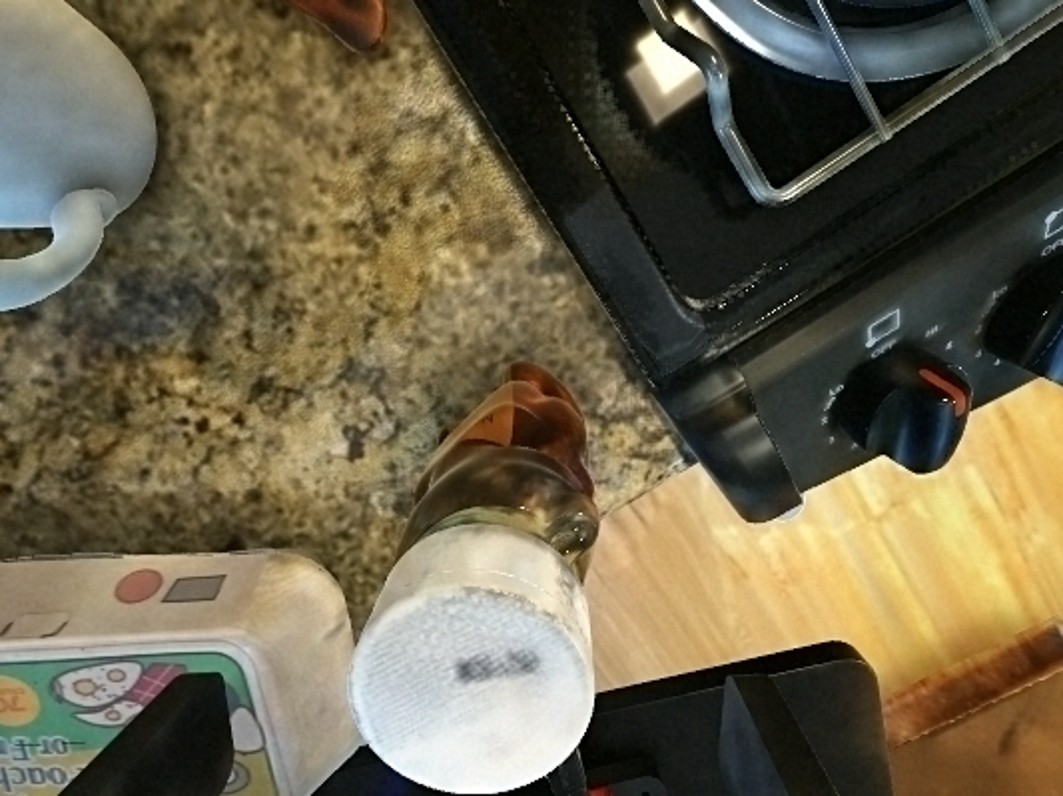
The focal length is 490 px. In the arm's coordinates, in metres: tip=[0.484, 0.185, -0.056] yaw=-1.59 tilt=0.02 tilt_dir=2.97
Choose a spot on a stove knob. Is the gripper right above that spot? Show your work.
Stove knob: pixel (926, 399)
Going straight down, the gripper lands at: (488, 631)
Gap right in the image ~ 0.160 m
Gap up in the image ~ 0.032 m
Image right, in the arm's axes = (cos(yaw), sin(yaw)) = (cos(-1.59), sin(-1.59)) = (-0.019, -1.000)
Image up, in the arm's axes = (-sin(yaw), cos(yaw)) = (1.000, -0.019)
Move = gap right * image right + gap up * image up = 0.160 * (-0.019, -1.000) + 0.032 * (1.000, -0.019) = (0.029, -0.161) m
New position = tip + move = (0.484, 0.185) + (0.029, -0.161) = (0.513, 0.024) m
Length of the move = sqrt(0.029**2 + (-0.161)**2) = 0.164 m
Lined up (within 0.02 m)? 0.164 >= 0.02, so no
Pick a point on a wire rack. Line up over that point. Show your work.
Wire rack: pixel (667, 32)
Going straight down, the gripper lands at: (488, 631)
Gap right in the image ~ 0.052 m
Gap up in the image ~ 0.155 m
Image right, in the arm's axes = (cos(yaw), sin(yaw)) = (cos(-1.59), sin(-1.59)) = (-0.019, -1.000)
Image up, in the arm's axes = (-sin(yaw), cos(yaw)) = (1.000, -0.019)
Move = gap right * image right + gap up * image up = 0.052 * (-0.019, -1.000) + 0.155 * (1.000, -0.019) = (0.154, -0.055) m
New position = tip + move = (0.484, 0.185) + (0.154, -0.055) = (0.638, 0.130) m
Length of the move = sqrt(0.154**2 + (-0.055)**2) = 0.164 m
Lined up to begin with (within 0.02 m)? 0.164 >= 0.02, so no
